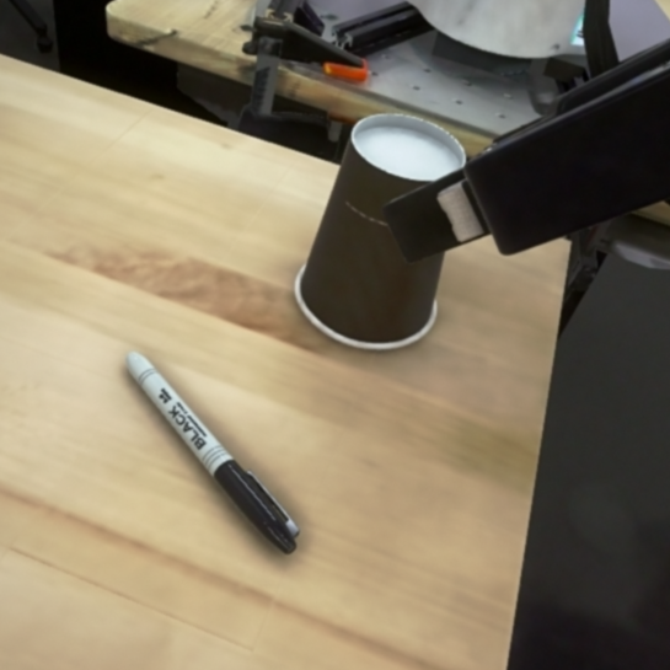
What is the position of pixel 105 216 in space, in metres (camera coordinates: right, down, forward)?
(-0.147, -0.075, 0.463)

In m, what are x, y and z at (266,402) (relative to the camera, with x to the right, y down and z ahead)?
(-0.036, 0.035, 0.380)

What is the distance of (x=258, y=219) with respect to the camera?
0.49m

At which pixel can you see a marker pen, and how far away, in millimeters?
[137, 368], 368 millimeters

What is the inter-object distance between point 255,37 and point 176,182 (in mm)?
195

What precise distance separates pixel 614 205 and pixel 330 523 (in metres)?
0.21

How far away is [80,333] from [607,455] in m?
1.41

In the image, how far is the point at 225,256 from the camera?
1.497 ft

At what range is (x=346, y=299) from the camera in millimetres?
405

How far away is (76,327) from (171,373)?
0.197 feet

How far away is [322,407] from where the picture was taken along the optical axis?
38.4 centimetres

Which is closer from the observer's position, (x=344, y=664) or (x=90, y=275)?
(x=344, y=664)

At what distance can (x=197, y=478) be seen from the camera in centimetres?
34.0

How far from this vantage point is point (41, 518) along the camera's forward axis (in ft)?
1.03

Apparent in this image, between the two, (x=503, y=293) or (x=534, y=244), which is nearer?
(x=534, y=244)

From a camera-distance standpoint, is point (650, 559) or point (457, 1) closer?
point (457, 1)

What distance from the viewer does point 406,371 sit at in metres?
0.41

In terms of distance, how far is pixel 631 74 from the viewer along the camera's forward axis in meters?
0.20
